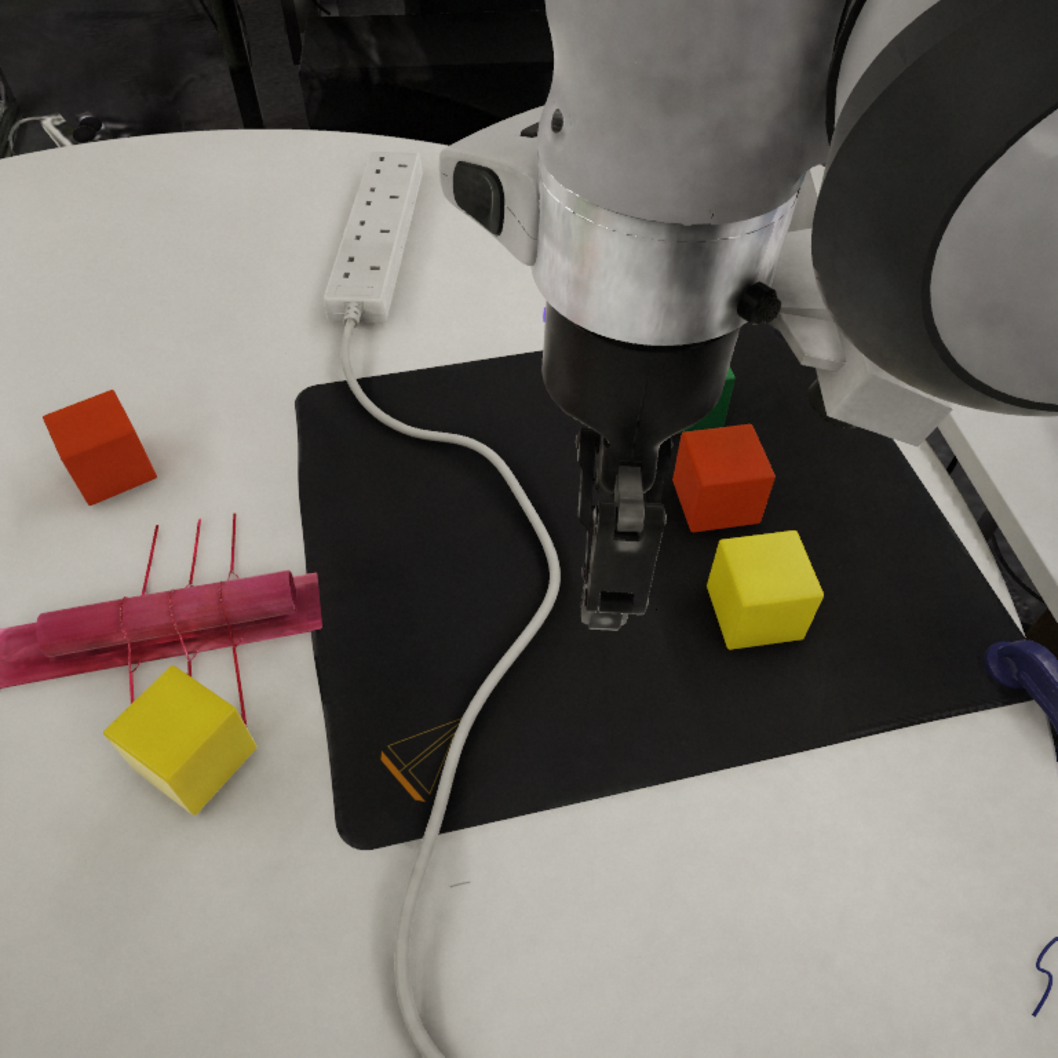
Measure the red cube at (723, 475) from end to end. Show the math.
Real size ≈ 6.7 cm
Edge pixels: (717, 428), (730, 527)
Size in pixels = √((730 - 717)² + (527 - 428)²) = 100 px
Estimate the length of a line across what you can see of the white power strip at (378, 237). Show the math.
Real size ≈ 5.4 cm
Edge pixels: (344, 229), (404, 244)
Size in pixels = √((404 - 344)² + (244 - 229)²) = 62 px
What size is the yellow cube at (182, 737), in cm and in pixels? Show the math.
Real size ≈ 6.7 cm
Edge pixels: (138, 697), (228, 778)
Size in pixels = √((228 - 138)² + (778 - 697)²) = 121 px
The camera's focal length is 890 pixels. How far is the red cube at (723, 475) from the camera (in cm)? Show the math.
Depth = focal length × real size / size in pixels = 890 × 6.7 / 100 = 59.6 cm
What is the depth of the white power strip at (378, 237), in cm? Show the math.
Depth = focal length × real size / size in pixels = 890 × 5.4 / 62 = 77.5 cm
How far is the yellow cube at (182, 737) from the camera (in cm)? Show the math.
Depth = focal length × real size / size in pixels = 890 × 6.7 / 121 = 49.3 cm
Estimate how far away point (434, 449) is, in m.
0.66
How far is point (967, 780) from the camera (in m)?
0.51
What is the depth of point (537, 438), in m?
0.67
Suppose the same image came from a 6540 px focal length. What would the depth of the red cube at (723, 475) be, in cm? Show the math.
Depth = focal length × real size / size in pixels = 6540 × 6.7 / 100 = 438.2 cm
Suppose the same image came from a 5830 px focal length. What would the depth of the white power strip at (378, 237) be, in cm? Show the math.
Depth = focal length × real size / size in pixels = 5830 × 5.4 / 62 = 507.8 cm
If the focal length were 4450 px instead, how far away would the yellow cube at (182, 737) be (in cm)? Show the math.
Depth = focal length × real size / size in pixels = 4450 × 6.7 / 121 = 246.4 cm
